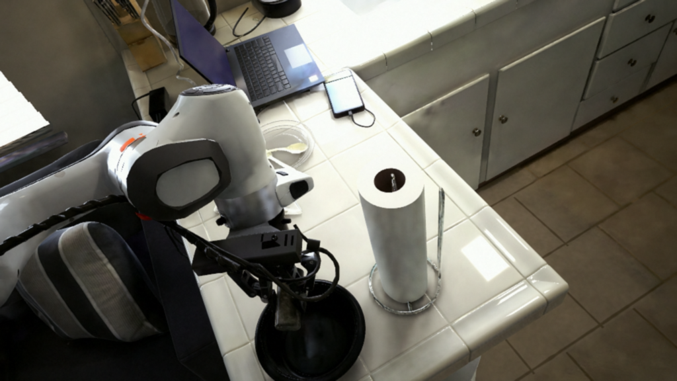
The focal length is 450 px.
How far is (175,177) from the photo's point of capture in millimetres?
482

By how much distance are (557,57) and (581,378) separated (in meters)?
1.117

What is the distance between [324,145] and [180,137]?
0.585m

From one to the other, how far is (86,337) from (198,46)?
35.80 inches

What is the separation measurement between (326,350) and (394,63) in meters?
0.835

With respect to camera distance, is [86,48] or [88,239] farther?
[86,48]

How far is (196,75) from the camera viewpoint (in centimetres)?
134.6

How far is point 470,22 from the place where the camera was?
1.302m

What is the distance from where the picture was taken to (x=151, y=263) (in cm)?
157.9

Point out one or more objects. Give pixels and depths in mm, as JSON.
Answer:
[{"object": "black power adapter", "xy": [160, 96], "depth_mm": 1246}, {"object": "metal paper towel holder", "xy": [441, 201], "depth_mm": 630}, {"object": "white paper towel roll", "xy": [404, 245], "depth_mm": 632}, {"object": "laptop", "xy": [273, 75], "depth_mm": 1229}]

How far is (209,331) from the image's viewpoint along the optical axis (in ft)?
3.743

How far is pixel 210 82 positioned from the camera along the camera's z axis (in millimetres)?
1072

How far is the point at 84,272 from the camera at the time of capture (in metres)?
1.194

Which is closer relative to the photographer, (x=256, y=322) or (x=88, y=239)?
(x=256, y=322)

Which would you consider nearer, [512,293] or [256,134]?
[256,134]

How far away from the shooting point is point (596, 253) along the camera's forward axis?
1756mm

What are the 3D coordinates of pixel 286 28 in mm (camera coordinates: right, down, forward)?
(-159, -498, 1373)

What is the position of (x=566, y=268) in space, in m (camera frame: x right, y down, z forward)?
(0.883, 0.304, 1.737)
